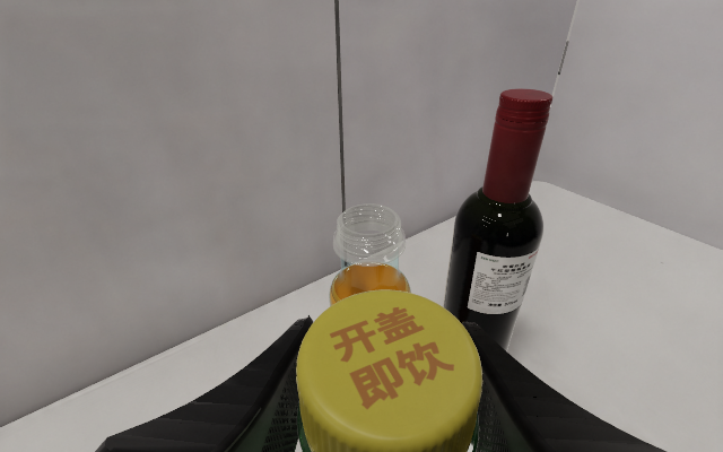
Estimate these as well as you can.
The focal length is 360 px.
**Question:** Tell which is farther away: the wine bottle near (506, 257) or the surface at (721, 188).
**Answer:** the surface at (721, 188)

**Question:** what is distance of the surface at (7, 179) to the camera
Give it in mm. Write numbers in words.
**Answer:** two hundred twenty-nine millimetres

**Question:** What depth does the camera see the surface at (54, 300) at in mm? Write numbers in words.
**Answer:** two hundred seventy-seven millimetres

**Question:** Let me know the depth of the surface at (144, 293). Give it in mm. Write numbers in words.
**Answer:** three hundred fifteen millimetres

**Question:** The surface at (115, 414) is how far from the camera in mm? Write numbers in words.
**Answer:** three hundred one millimetres

